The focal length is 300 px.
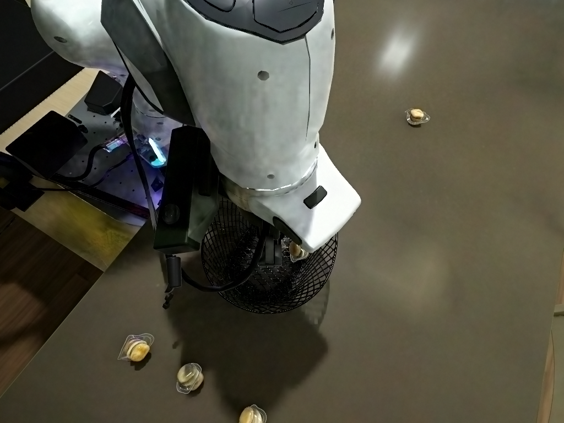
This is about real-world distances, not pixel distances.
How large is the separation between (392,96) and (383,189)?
0.778 ft

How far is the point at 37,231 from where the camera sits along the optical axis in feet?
4.722

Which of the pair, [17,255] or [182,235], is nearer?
[182,235]

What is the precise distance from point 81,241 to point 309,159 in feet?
2.157

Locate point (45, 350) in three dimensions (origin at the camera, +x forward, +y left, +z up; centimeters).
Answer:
(42.5, 33.1, -19.4)

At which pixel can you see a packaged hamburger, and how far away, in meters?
(415, 114), 0.603 meters

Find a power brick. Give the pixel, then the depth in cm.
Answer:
(109, 91), 80.8 cm

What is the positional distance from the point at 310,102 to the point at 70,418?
49.3 cm

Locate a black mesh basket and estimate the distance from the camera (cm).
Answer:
[222, 295], 35.8 cm

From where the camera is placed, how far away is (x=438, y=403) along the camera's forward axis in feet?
1.376

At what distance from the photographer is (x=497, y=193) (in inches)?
22.34

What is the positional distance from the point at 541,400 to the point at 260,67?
1.742 m

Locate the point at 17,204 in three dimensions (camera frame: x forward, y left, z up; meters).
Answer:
(0.703, 0.612, 0.016)

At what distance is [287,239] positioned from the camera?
50.9cm

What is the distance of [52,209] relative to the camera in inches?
27.79

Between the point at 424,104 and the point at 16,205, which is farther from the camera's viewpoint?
the point at 16,205

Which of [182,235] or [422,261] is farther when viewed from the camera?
[422,261]

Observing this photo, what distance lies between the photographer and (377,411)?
0.413 metres

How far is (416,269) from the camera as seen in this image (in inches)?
19.63

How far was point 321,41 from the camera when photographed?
0.143 meters
